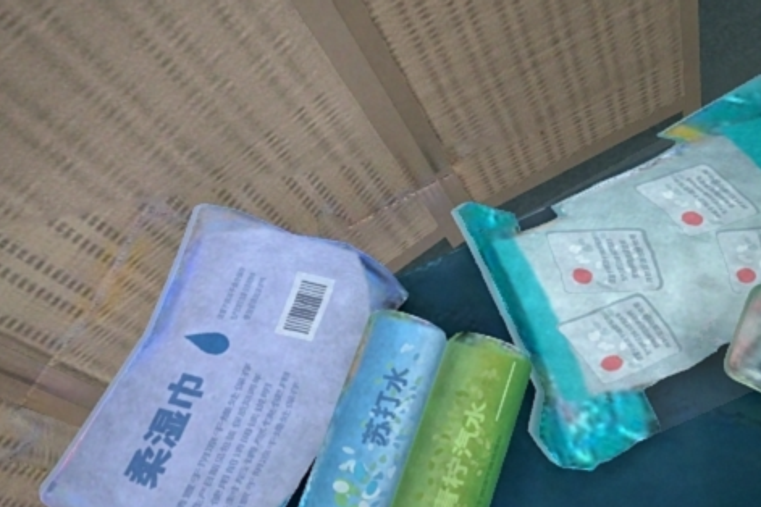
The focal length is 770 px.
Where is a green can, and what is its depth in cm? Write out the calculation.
Pixel: (475, 388)
Endpoints: (410, 449), (497, 478)
Size in the image = √((497 - 410)² + (478 - 449)²) = 92 px
True size ≈ 5.2 cm
Distance from the camera = focal length · true size / size in the image = 770 · 5.2 / 92 = 43.5 cm
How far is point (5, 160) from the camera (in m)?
0.832
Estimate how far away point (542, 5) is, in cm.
103.2
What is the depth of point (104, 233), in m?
0.972
